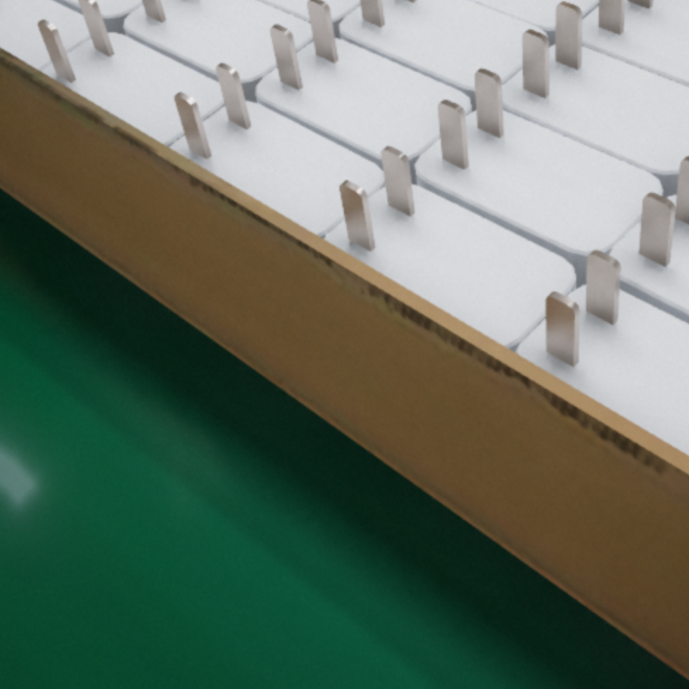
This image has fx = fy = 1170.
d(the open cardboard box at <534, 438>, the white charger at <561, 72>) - 101 millimetres
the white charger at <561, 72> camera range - 269 millimetres
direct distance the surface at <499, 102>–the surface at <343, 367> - 66 millimetres
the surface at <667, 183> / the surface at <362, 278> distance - 74 millimetres
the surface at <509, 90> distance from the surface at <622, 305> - 70 millimetres
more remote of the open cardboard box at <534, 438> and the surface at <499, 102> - the surface at <499, 102>
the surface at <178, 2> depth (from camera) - 310 millimetres
